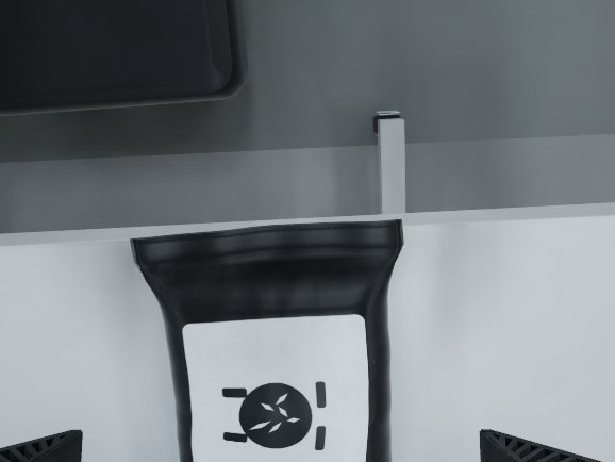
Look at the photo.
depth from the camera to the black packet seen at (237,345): 0.156 m.
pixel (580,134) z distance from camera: 0.899 m.
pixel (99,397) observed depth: 0.194 m.
